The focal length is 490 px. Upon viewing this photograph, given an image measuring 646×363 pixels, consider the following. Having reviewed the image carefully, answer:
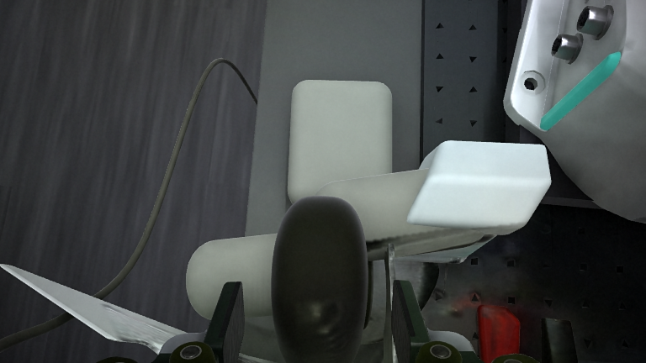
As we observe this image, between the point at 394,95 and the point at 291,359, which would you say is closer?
the point at 291,359

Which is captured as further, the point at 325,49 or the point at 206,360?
the point at 325,49

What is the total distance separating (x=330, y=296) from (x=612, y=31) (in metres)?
0.198

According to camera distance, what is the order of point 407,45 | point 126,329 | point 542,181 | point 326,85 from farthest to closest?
point 407,45, point 326,85, point 542,181, point 126,329

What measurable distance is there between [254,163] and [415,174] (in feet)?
0.493

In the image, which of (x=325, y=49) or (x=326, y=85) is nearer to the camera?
(x=326, y=85)

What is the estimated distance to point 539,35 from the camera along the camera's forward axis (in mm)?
313

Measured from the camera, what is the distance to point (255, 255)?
0.202 m

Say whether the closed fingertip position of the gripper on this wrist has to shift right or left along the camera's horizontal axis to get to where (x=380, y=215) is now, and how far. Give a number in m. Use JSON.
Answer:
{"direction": "right", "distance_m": 0.030}

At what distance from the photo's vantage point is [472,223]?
0.234m

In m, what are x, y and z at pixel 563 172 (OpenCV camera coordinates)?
(0.150, -0.005, 0.303)

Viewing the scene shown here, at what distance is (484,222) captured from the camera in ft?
0.766

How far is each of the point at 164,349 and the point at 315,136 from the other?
0.198 meters

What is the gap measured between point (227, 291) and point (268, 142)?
0.207 metres

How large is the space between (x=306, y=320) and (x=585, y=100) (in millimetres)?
191

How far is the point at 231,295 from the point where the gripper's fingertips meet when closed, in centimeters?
3.5

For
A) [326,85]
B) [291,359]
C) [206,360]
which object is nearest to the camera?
[206,360]

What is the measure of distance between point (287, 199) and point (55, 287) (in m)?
0.182

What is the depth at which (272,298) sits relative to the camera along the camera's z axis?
18.5cm

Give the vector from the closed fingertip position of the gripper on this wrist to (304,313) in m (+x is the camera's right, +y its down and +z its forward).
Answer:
(-0.004, 0.003, -0.013)

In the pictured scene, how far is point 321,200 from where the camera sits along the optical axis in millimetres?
203

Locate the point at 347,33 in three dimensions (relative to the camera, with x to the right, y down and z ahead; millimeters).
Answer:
(20, -117, 382)

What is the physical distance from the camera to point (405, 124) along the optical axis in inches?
14.48

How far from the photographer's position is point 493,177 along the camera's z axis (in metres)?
0.232

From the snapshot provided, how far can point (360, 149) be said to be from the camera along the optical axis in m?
0.319

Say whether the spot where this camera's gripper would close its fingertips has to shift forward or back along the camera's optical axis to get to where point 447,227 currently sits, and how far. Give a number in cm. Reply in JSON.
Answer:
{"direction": "forward", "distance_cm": 5.3}

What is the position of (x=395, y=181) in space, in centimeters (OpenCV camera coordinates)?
(3.7, 0.0, 24.4)
